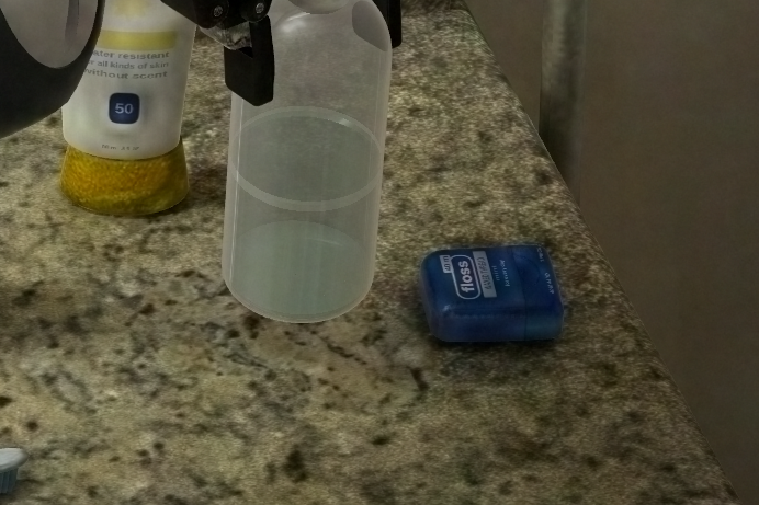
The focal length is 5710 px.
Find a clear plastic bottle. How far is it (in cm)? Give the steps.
Pixel: (314, 255)
Edge pixels: (229, 146), (383, 159)
Size in pixels = sqrt((383 - 229)**2 + (159 - 146)**2) = 155 px
Real size ~ 5.8 cm
Depth = focal length * real size / size in pixels = 5710 * 5.8 / 155 = 213.7 cm
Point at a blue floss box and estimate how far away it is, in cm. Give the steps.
Pixel: (473, 289)
Edge pixels: (421, 297), (559, 290)
Size in pixels = sqrt((559 - 421)**2 + (297 - 290)**2) = 138 px
Real size ~ 5.3 cm
Depth = focal length * real size / size in pixels = 5710 * 5.3 / 138 = 219.3 cm
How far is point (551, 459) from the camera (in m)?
2.139
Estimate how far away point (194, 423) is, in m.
2.143
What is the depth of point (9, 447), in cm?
212.7
